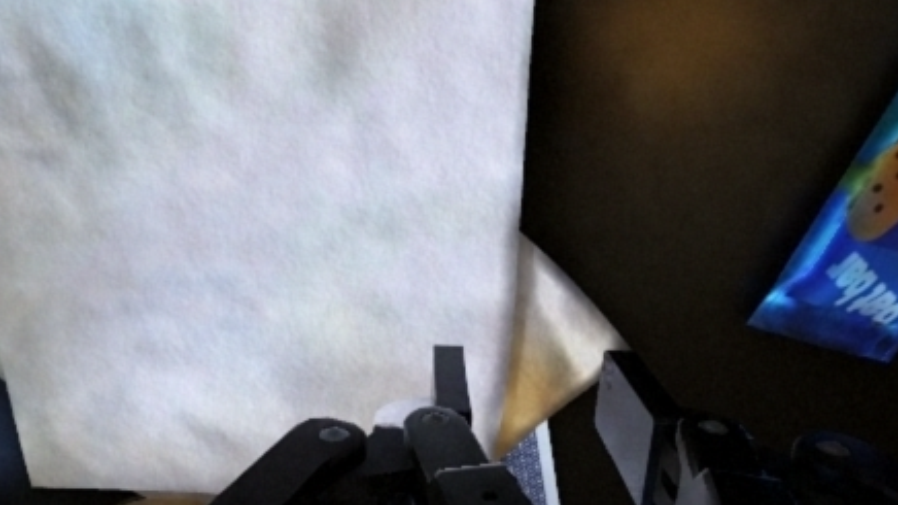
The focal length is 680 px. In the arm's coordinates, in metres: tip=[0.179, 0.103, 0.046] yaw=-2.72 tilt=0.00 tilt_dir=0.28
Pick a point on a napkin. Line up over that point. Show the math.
Napkin: at (546, 326)
Going straight down, the gripper lands at: (505, 317)
Gap right in the picture ≈ 0.015 m
Gap up in the picture ≈ -0.004 m
Picture right, in the arm's axes = (cos(yaw), sin(yaw)) = (cos(-2.72), sin(-2.72)) = (-0.912, -0.409)
Picture up, in the arm's axes = (-sin(yaw), cos(yaw)) = (0.409, -0.912)
Move = gap right × picture right + gap up × picture up = 0.015 × (-0.912, -0.409) + (-0.004) × (0.409, -0.912) = (-0.015, -0.002) m
Goal = tip + move = (0.179, 0.103) + (-0.015, -0.002) = (0.164, 0.101) m
Length of the move = √((-0.015)² + (-0.002)²) = 0.015 m
Lined up already (within 0.02 m)? 0.015 < 0.02, so yes
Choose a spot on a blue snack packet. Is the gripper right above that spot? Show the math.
Blue snack packet: at (857, 240)
Going straight down, the gripper lands at: (505, 317)
Gap right in the picture ≈ 0.098 m
Gap up in the picture ≈ 0.030 m
Picture right, in the arm's axes = (cos(yaw), sin(yaw)) = (cos(-2.72), sin(-2.72)) = (-0.912, -0.409)
Picture up, in the arm's axes = (-sin(yaw), cos(yaw)) = (0.409, -0.912)
Move = gap right × picture right + gap up × picture up = 0.098 × (-0.912, -0.409) + 0.030 × (0.409, -0.912) = (-0.077, -0.067) m
Goal = tip + move = (0.179, 0.103) + (-0.077, -0.067) = (0.102, 0.036) m
Length of the move = √((-0.077)² + (-0.067)²) = 0.102 m
Lined up (within 0.02 m)? 0.102 ≥ 0.02, so no
